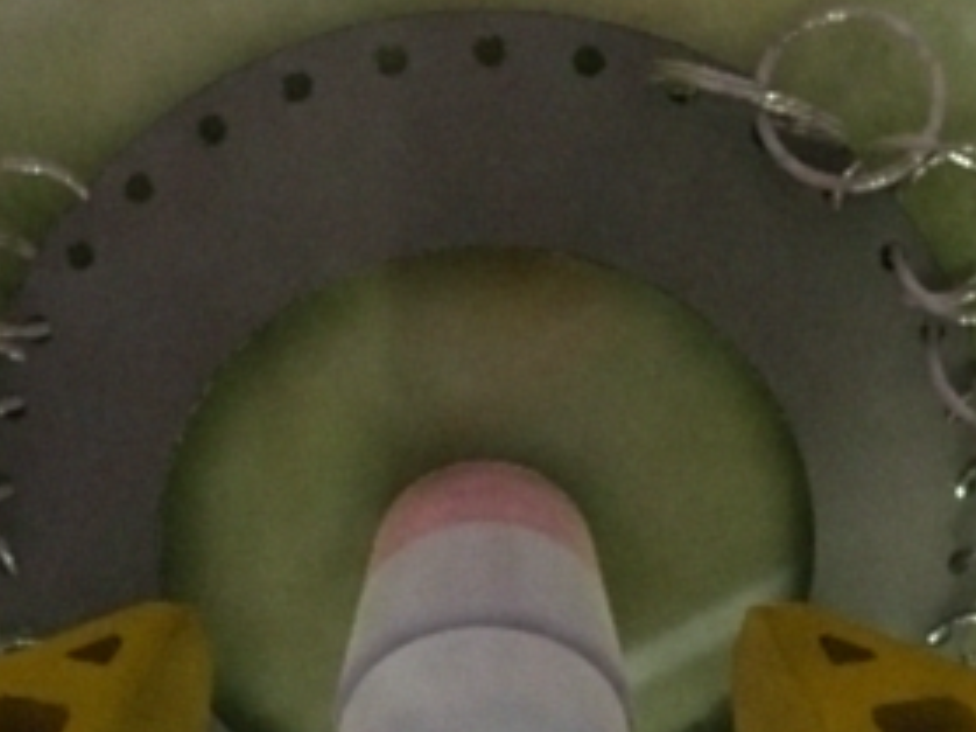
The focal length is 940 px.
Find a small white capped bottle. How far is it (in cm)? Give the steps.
Location: (488, 544)
Edges: (360, 604), (608, 604)
Apparent size = 608 - 360 = 248 px
Actual size ≈ 2.5 cm
Depth = focal length · actual size / apparent size = 940 · 2.5 / 248 = 9.5 cm
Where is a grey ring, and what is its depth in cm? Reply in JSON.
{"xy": [655, 190], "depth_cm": 10.8}
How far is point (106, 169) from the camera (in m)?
0.107
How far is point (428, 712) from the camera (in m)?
0.066
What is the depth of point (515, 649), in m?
0.073
